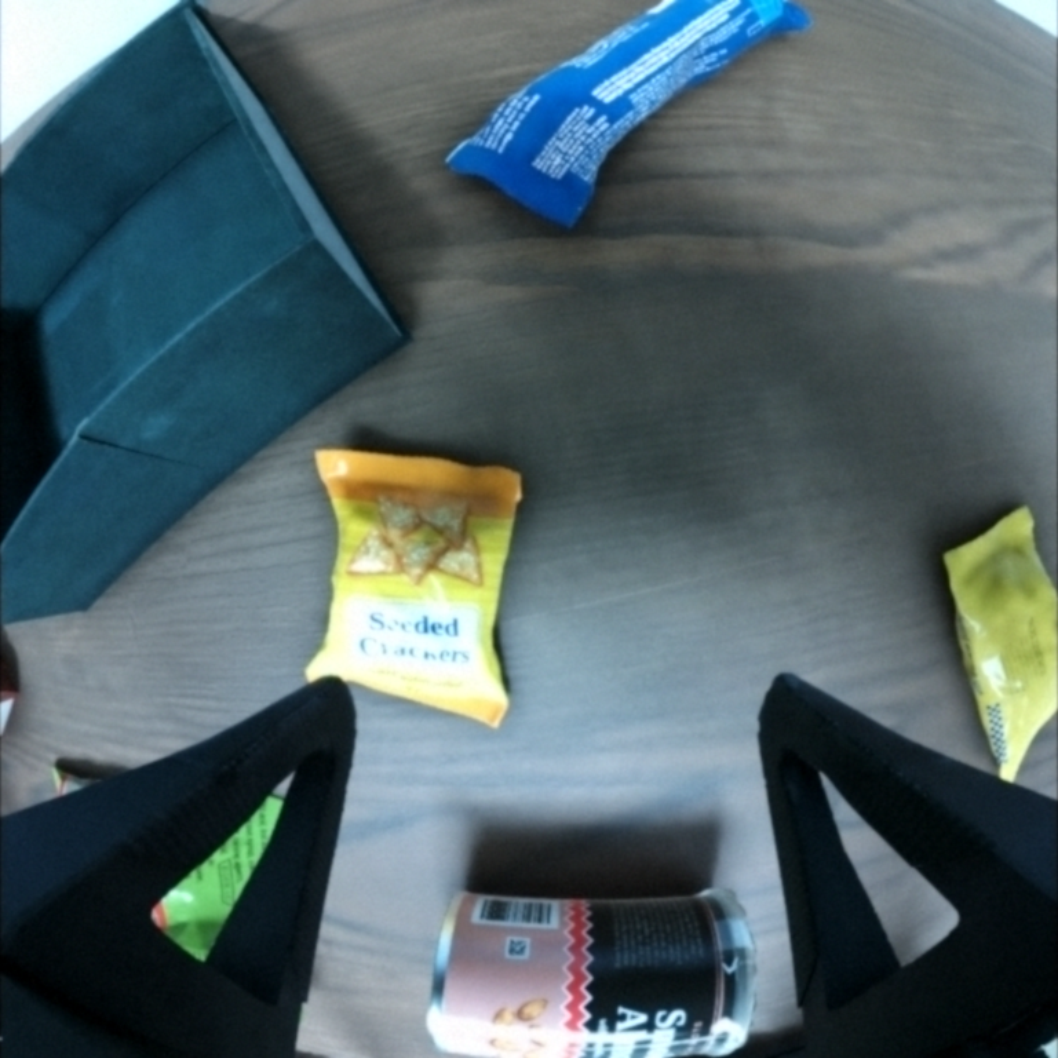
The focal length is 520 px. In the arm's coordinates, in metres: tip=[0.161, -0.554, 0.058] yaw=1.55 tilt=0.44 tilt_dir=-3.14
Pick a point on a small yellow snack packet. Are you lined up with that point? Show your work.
Small yellow snack packet: pixel (390, 568)
Where the gripper would land: (557, 628)
Gap right in the image ≈ -0.047 m
Gap up in the image ≈ 0.022 m
Image right, in the arm's axes = (cos(yaw), sin(yaw)) = (cos(1.55), sin(1.55)) = (0.021, 1.000)
Image up, in the arm's axes = (-sin(yaw), cos(yaw)) = (-1.000, 0.021)
Move = gap right × image right + gap up × image up = -0.047 × (0.021, 1.000) + 0.022 × (-1.000, 0.021) = (-0.023, -0.047) m
Target = tip + move = (0.161, -0.554) + (-0.023, -0.047) = (0.138, -0.601) m
Distance to move = √((-0.023)² + (-0.047)²) = 0.052 m
Lined up (within 0.02 m)? 0.052 ≥ 0.02, so no
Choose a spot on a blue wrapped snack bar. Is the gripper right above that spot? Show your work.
Blue wrapped snack bar: pixel (564, 139)
Where the gripper would land: (557, 628)
Gap right in the image ≈ 0.005 m
Gap up in the image ≈ 0.166 m
Image right, in the arm's axes = (cos(yaw), sin(yaw)) = (cos(1.55), sin(1.55)) = (0.021, 1.000)
Image up, in the arm's axes = (-sin(yaw), cos(yaw)) = (-1.000, 0.021)
Move = gap right × image right + gap up × image up = 0.005 × (0.021, 1.000) + 0.166 × (-1.000, 0.021) = (-0.166, 0.008) m
Target = tip + move = (0.161, -0.554) + (-0.166, 0.008) = (-0.005, -0.546) m
Distance to move = √((-0.166)² + 0.008²) = 0.166 m
Lined up (within 0.02 m)? 0.166 ≥ 0.02, so no
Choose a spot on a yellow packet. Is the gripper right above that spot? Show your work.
Yellow packet: pixel (996, 650)
Where the gripper would land: (557, 628)
Gap right in the image ≈ 0.177 m
Gap up in the image ≈ -0.015 m
Image right, in the arm's axes = (cos(yaw), sin(yaw)) = (cos(1.55), sin(1.55)) = (0.021, 1.000)
Image up, in the arm's axes = (-sin(yaw), cos(yaw)) = (-1.000, 0.021)
Move = gap right × image right + gap up × image up = 0.177 × (0.021, 1.000) + (-0.015) × (-1.000, 0.021) = (0.019, 0.177) m
Target = tip + move = (0.161, -0.554) + (0.019, 0.177) = (0.180, -0.377) m
Distance to move = √(0.019² + 0.177²) = 0.178 m
Lined up (within 0.02 m)? 0.178 ≥ 0.02, so no
